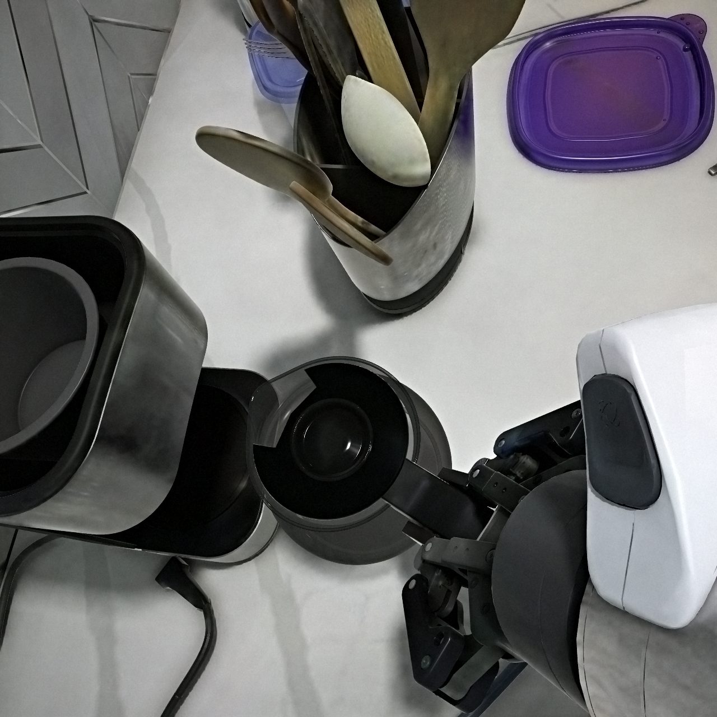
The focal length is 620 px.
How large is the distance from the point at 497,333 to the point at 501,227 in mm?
100

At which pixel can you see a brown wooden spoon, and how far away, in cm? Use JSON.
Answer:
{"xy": [355, 238], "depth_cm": 24.0}

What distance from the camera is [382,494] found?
328 mm

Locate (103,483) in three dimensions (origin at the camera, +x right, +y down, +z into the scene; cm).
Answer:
(-11.0, 5.4, 26.8)

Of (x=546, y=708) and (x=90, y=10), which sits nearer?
(x=546, y=708)

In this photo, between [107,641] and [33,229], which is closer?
[33,229]

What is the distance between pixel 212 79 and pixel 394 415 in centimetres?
51.3

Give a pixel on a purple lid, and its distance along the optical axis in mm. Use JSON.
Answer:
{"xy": [632, 64], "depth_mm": 567}

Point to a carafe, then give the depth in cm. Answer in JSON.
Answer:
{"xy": [337, 420], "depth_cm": 35.2}

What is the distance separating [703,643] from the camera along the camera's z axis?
12.4 cm

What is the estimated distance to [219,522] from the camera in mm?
440

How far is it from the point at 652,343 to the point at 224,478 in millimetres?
360

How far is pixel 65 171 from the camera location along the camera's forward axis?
22.33 inches

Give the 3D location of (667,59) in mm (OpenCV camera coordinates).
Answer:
(279, -270, 561)

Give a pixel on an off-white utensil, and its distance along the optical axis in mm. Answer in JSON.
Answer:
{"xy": [370, 115], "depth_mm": 367}

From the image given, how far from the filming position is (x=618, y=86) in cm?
56.1

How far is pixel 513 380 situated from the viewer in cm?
48.1

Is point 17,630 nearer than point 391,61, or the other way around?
point 391,61

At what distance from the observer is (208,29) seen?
0.716 metres

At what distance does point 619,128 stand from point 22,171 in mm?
512

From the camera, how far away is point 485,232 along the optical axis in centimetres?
53.5
